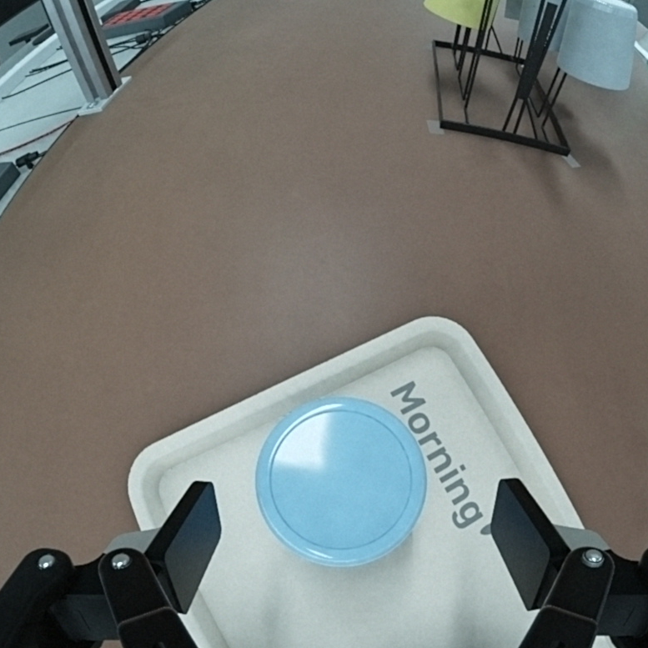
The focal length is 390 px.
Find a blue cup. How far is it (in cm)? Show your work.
Pixel: (331, 460)
Endpoints: (255, 482), (426, 482)
Size in pixels = 426 − 255 = 171 px
Physical size ≈ 5.6 cm
Distance from the camera = focal length × physical size ÷ size in pixels = 390 × 5.6 ÷ 171 = 12.8 cm
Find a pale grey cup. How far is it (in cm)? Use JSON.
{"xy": [598, 21], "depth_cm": 18.8}
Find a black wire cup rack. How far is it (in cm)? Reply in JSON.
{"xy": [540, 48], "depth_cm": 22.3}
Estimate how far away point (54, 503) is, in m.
0.188
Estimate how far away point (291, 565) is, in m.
0.181
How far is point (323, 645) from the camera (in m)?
0.165
